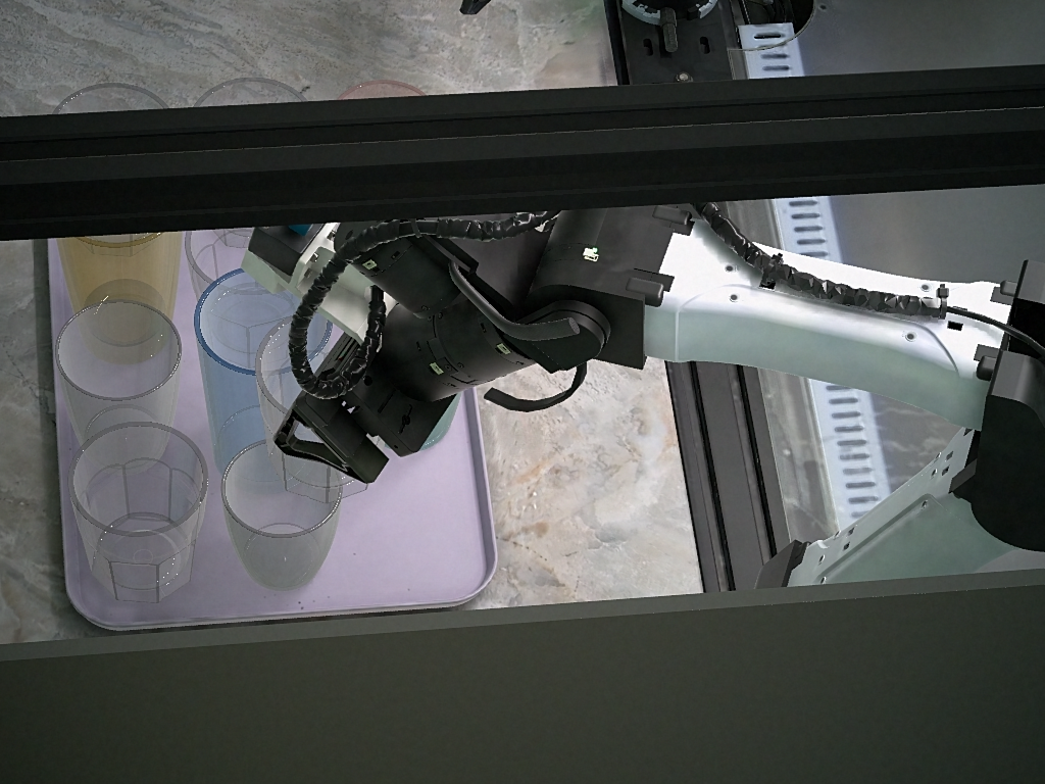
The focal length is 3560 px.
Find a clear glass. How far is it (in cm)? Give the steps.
Pixel: (122, 340)
Edges: (59, 380), (181, 355)
Size in pixels = √((181 - 59)² + (380 - 355)²) = 125 px
True size ≈ 7.5 cm
Depth = focal length · true size / size in pixels = 3560 · 7.5 / 125 = 213.6 cm
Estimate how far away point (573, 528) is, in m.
2.235
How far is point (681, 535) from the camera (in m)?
2.236
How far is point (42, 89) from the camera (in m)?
2.424
